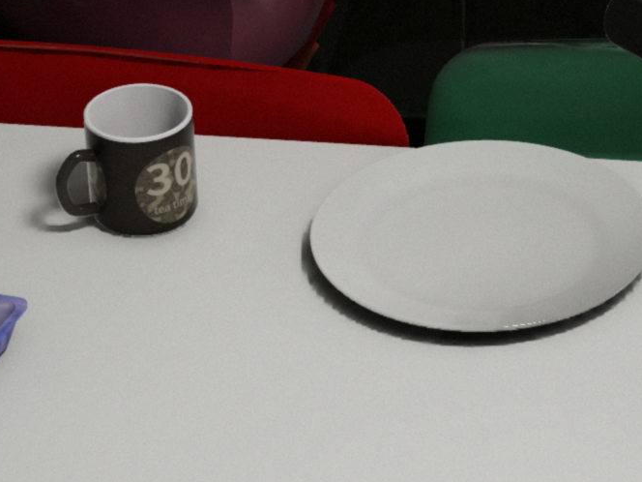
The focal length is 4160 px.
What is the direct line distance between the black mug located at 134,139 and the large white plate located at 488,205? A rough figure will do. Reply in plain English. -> The Euclidean distance from the black mug located at 134,139 to the large white plate located at 488,205 measures 1 foot.
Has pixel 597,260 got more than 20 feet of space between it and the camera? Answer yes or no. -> No.
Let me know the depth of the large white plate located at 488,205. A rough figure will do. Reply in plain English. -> In this image, the depth of the large white plate located at 488,205 is roughly 11 feet.
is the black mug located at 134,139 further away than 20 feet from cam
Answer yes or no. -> No.
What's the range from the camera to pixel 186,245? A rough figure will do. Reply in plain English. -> Pixel 186,245 appears at a camera distance of 11 feet.
